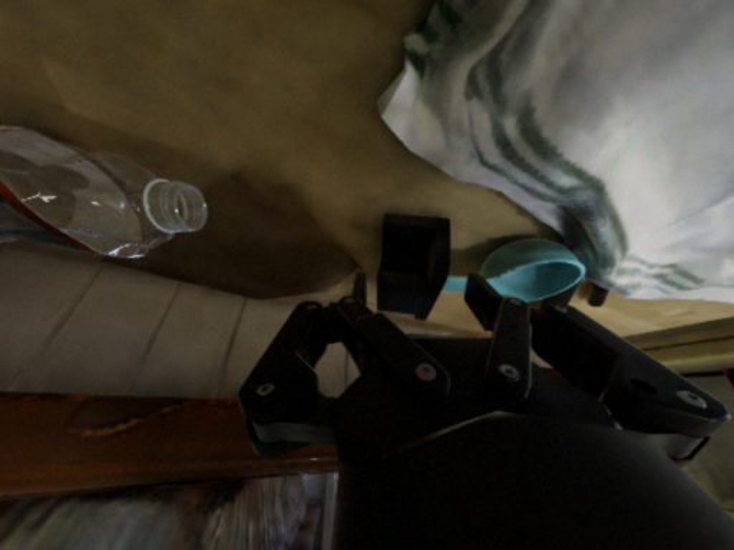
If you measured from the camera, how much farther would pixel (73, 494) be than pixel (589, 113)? The distance from the camera to pixel (73, 494) exceeds that to pixel (589, 113) by 0.8 inches.
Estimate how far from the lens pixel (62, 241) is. Looking through the camera, pixel (62, 241) is about 4.9 inches away.
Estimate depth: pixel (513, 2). The z-distance from the camera to pixel (513, 2) is 2.7 inches.
